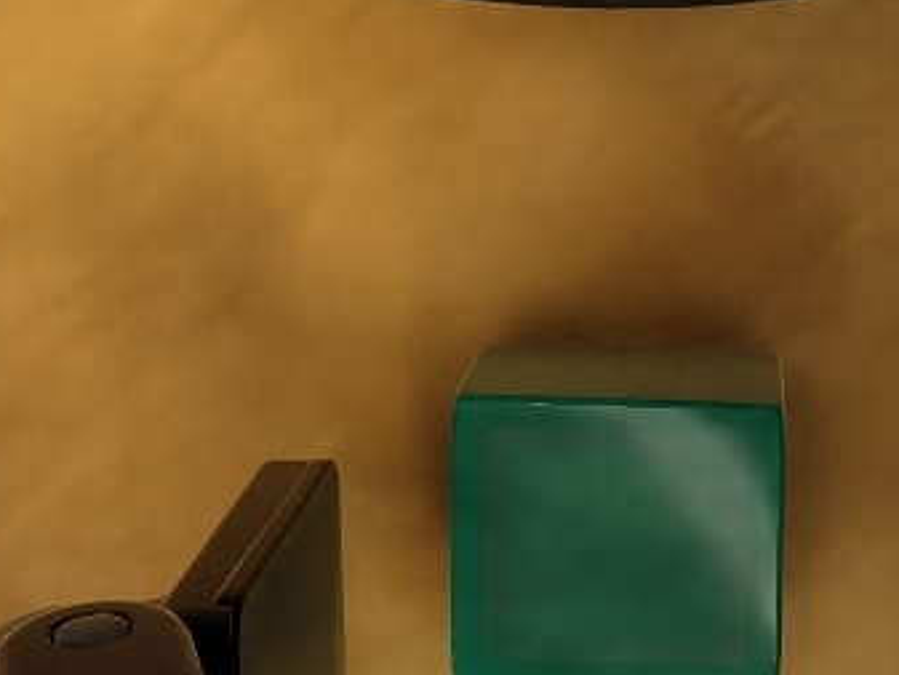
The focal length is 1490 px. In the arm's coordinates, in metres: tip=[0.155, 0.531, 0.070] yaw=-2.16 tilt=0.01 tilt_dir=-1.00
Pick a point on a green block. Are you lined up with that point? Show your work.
Green block: pixel (657, 454)
Going straight down, the gripper lands at: (630, 521)
Error right in the image ≈ 0.002 m
Error up in the image ≈ 0.007 m
Image right, in the arm's axes = (cos(yaw), sin(yaw)) = (cos(-2.16), sin(-2.16)) = (-0.556, -0.831)
Image up, in the arm's axes = (-sin(yaw), cos(yaw)) = (0.831, -0.556)
Move = error right * image right + error up * image up = 0.002 * (-0.556, -0.831) + 0.007 * (0.831, -0.556) = (0.005, -0.006) m
Target = tip + move = (0.155, 0.531) + (0.005, -0.006) = (0.160, 0.525) m
Length of the move = sqrt(0.005^2 + (-0.006)^2) = 0.008 m
Lined up (within 0.02 m)? 0.008 < 0.02, so yes
